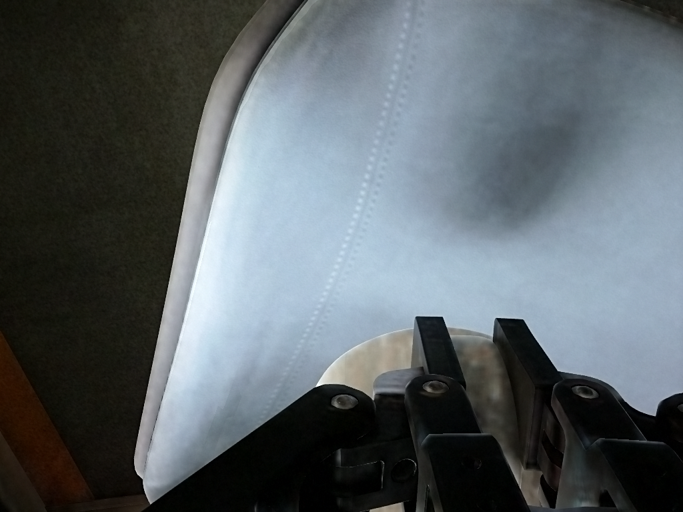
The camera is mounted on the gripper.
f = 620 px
- pixel (177, 127) distance from lens: 37.4 in
- pixel (26, 261) camera depth: 42.7 in
- depth offset pixel (27, 139) relative to pixel (485, 445): 35.0 in
- pixel (298, 27) camera distance: 10.0 in
- true distance pixel (610, 483) to pixel (27, 139): 41.9 in
- camera range to pixel (610, 483): 3.7 in
